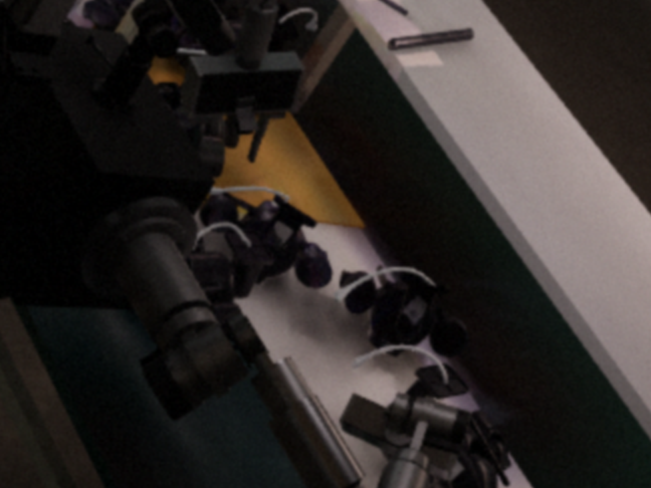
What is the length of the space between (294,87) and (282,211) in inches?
12.10

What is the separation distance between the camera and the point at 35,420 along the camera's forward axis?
3.441 m

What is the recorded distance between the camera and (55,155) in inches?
93.73

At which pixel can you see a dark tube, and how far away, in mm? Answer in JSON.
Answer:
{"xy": [400, 41], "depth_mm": 2890}

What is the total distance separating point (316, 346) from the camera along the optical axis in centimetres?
310.1

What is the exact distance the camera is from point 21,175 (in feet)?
7.976

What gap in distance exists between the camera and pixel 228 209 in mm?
3079

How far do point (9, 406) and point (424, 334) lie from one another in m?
0.812

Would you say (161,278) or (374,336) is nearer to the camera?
(161,278)

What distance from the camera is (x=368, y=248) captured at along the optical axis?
3.420m

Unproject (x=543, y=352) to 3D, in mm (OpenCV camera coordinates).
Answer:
(388, 193, 3480)

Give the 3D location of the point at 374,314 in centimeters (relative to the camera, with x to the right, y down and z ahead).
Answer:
(7.8, 11.2, 311.6)

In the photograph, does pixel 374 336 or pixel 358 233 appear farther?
pixel 358 233

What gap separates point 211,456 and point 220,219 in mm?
477

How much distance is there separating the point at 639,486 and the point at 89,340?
1.049 m

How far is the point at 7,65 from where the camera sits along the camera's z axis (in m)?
2.257

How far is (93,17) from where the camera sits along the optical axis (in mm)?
3395

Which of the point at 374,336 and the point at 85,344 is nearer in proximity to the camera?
the point at 85,344
